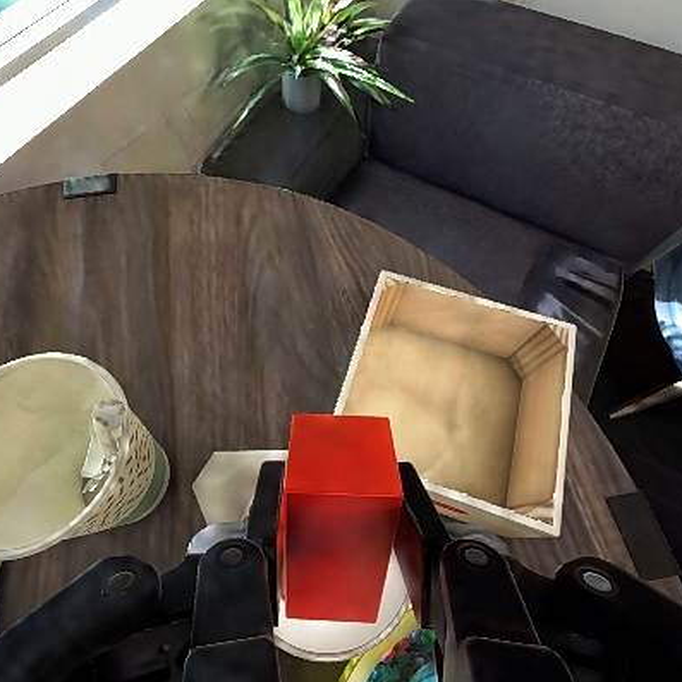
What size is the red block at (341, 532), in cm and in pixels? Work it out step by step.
True span ≈ 6.4 cm
Edge pixels: (338, 621), (346, 415)
Span in pixels = √((346 − 338)² + (621 − 415)²) = 206 px
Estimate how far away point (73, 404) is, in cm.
23.9
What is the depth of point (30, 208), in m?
0.388
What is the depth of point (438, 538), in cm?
8.5
